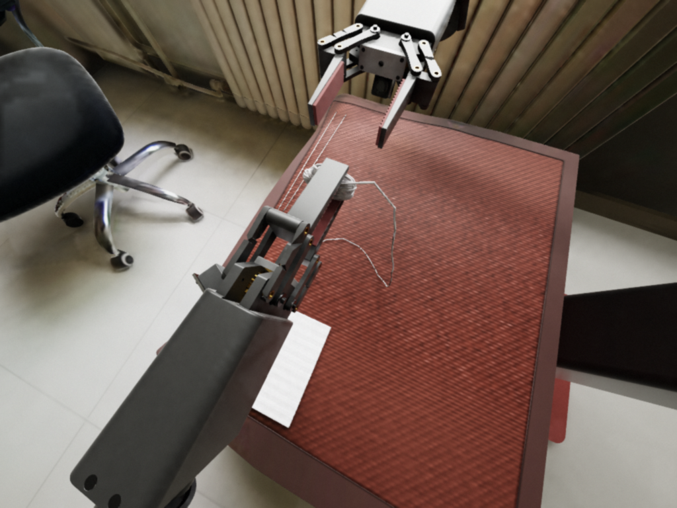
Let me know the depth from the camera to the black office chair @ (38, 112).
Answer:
53.6 cm
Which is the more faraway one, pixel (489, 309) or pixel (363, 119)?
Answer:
pixel (363, 119)
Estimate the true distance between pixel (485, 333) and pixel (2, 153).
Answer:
115.7 cm
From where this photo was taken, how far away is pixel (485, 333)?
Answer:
37.4 cm
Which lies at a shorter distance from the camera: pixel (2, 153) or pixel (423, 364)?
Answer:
pixel (423, 364)
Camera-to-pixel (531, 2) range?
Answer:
41.5 cm
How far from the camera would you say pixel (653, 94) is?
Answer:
45.5 cm
